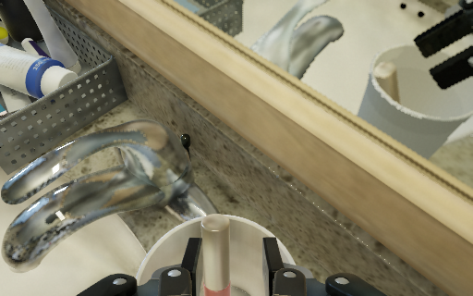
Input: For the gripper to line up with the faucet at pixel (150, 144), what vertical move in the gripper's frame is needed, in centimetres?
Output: 4.4 up
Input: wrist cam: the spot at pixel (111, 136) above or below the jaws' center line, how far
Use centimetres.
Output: 5.3 up
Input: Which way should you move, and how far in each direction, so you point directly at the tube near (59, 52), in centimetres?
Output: 20.2 left; 13.1 up
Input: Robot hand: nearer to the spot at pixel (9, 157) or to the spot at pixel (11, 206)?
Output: spot at pixel (9, 157)
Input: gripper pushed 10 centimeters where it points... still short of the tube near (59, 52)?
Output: Yes.
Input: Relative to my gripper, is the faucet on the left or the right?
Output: left
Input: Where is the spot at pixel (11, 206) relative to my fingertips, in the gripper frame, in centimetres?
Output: 26.7 left; 5.0 down; 24.1 forward
